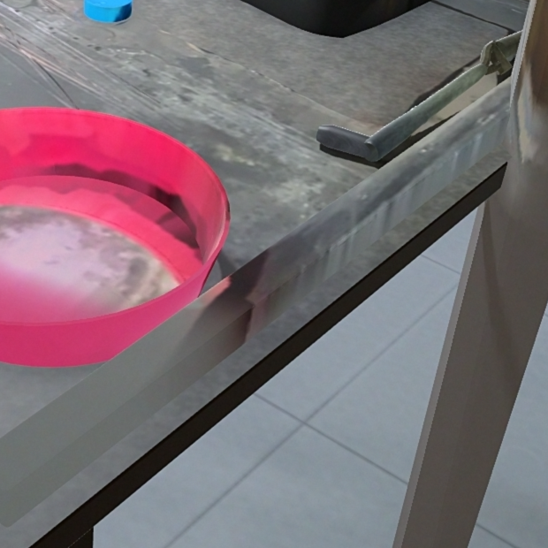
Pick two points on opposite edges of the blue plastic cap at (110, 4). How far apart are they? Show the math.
Actual size ~ 3.0 cm
Edges: (84, 4), (131, 4)
Size in pixels = 131 - 84 = 47 px
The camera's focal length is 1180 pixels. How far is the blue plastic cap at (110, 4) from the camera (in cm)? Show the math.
Distance = focal length * actual size / size in pixels = 1180 * 3.0 / 47 = 75.3 cm
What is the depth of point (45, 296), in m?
0.511
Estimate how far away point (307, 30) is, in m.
0.756
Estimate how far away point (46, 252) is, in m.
0.537
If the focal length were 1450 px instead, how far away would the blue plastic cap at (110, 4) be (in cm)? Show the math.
Distance = focal length * actual size / size in pixels = 1450 * 3.0 / 47 = 92.6 cm
